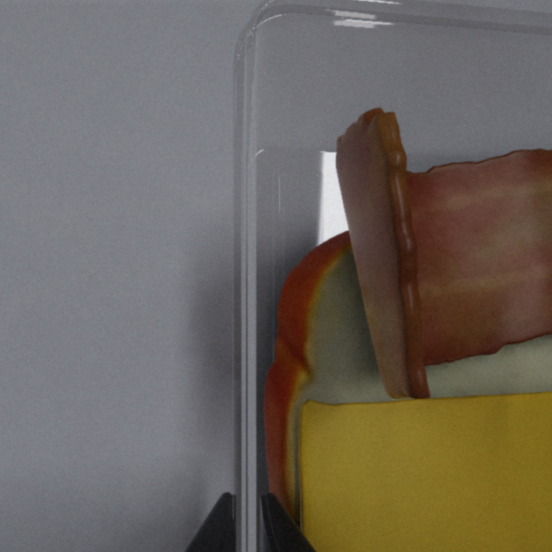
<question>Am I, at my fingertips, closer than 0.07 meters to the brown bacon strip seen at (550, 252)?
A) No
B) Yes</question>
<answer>A</answer>
